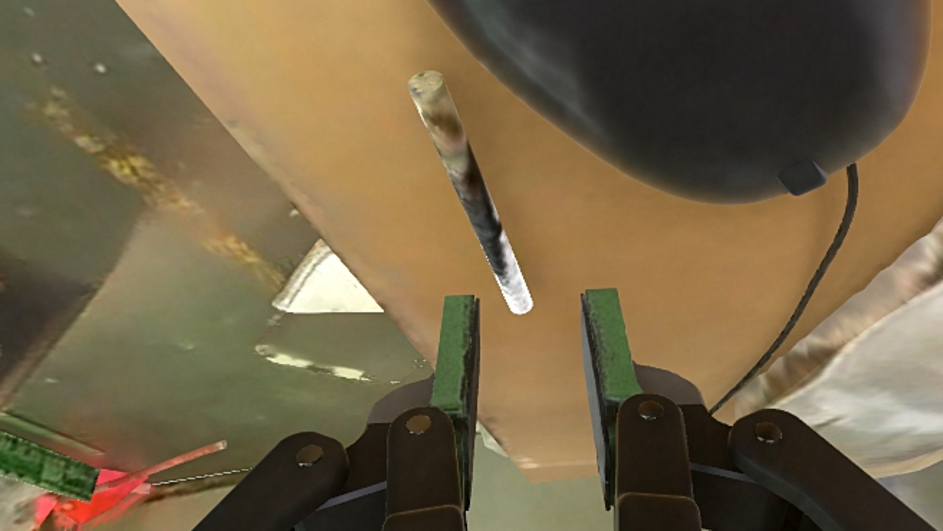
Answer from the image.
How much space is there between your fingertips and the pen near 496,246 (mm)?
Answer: 23
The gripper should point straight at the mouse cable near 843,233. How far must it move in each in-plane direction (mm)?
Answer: 79 to the right, then 19 up
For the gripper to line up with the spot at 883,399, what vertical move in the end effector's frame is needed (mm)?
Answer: 53 down
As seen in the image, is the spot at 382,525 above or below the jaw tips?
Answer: below
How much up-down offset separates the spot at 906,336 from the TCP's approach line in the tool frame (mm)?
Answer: 16 down
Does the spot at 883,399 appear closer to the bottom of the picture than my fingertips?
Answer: yes
